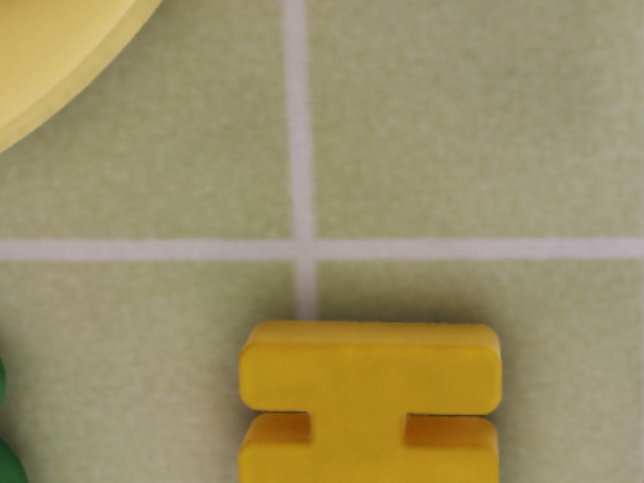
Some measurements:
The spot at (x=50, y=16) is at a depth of 15 centimetres.
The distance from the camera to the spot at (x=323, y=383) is 16 centimetres.
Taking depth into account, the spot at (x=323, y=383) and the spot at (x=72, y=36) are 5 centimetres apart.
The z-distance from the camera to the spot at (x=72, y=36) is 14 centimetres.
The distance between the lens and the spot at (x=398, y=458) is 16 centimetres.
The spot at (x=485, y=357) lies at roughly 15 centimetres from the camera.
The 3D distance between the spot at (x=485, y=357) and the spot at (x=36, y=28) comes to 7 centimetres.
